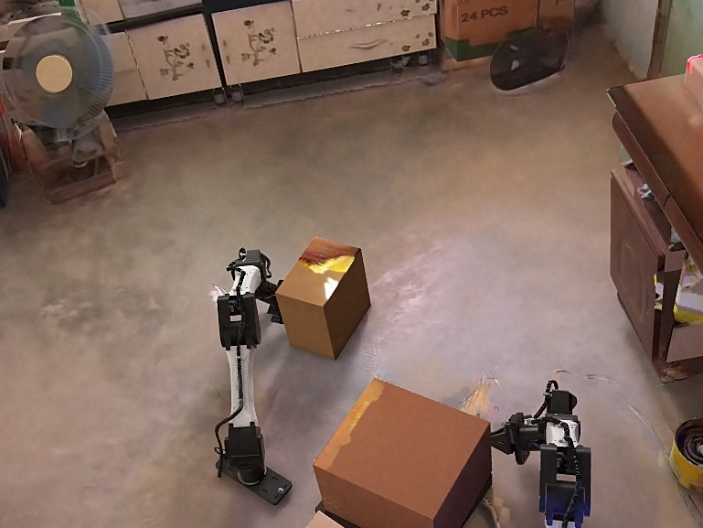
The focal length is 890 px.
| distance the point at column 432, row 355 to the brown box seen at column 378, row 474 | 57 centimeters |
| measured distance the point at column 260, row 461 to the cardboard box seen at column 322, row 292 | 46 centimeters |
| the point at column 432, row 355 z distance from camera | 237 centimeters |
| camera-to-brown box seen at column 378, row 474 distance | 186 centimeters |
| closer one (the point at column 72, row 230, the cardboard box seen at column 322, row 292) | the cardboard box seen at column 322, row 292 |
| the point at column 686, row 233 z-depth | 174 centimeters |
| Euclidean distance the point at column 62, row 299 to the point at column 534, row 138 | 161 centimeters |
